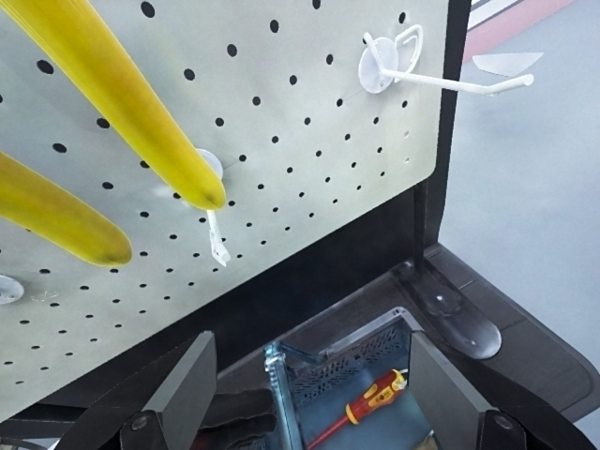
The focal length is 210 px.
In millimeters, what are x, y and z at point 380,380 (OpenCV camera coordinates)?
(124, 239, 330)

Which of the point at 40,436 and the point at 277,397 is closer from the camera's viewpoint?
the point at 277,397

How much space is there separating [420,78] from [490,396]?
15.8 cm

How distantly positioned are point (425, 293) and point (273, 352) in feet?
1.122

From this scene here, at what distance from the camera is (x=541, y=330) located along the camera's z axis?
32.5 cm

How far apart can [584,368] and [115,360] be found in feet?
2.169

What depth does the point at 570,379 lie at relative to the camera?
0.285 m

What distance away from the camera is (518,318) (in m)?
0.343

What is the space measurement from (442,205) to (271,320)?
0.382 metres

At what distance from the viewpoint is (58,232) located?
0.198ft

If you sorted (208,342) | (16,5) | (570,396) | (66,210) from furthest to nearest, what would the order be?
(570,396)
(208,342)
(66,210)
(16,5)

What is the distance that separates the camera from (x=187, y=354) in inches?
3.21

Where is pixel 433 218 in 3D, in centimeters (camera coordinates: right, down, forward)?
(24.9, -1.1, 40.0)

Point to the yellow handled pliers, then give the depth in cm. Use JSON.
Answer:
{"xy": [93, 69], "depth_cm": 4.4}

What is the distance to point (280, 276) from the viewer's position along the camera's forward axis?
354 mm

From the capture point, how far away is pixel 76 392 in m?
0.330

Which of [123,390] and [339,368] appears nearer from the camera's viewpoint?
[123,390]

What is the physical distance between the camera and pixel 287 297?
395 millimetres
